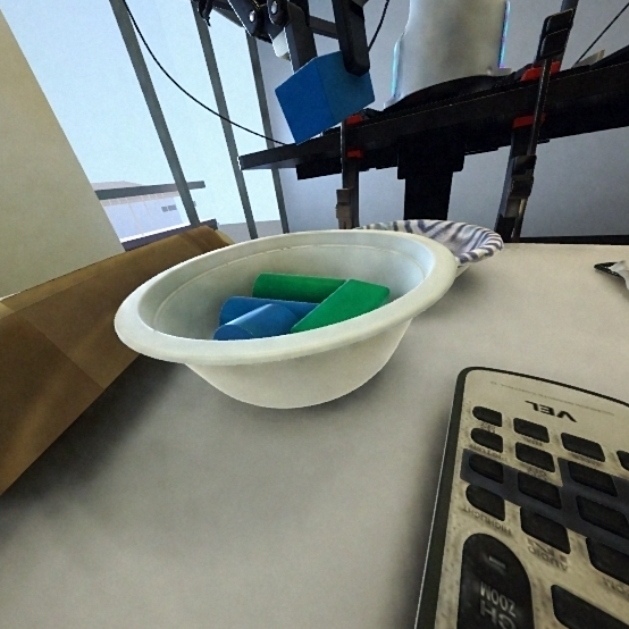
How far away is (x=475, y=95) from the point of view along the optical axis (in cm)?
28.2

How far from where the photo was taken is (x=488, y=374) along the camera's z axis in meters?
0.09

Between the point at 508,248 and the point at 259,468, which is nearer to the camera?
the point at 259,468

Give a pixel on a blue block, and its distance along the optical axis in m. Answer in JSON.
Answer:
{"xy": [333, 91], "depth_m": 0.124}

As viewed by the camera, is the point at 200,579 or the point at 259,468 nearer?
the point at 200,579

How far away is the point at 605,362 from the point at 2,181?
1.73 m

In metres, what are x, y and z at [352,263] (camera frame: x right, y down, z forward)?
(0.027, -0.038, 0.175)

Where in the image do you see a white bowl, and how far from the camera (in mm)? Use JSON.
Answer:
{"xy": [416, 262], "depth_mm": 125}

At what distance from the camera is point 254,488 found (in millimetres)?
88

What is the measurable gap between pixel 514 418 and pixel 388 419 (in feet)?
0.15

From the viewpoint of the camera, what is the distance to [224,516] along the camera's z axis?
8.2 centimetres

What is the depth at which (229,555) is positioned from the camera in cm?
7.3

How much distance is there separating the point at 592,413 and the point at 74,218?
173.4 centimetres

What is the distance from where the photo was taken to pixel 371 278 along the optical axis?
16.4 cm

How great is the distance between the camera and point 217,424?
4.49 inches

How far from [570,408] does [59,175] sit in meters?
1.76

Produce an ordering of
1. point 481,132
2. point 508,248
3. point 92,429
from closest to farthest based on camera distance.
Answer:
1. point 92,429
2. point 508,248
3. point 481,132

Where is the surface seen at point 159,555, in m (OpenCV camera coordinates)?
(-0.049, 0.075, 0.075)

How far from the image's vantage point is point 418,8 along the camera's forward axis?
0.34 m
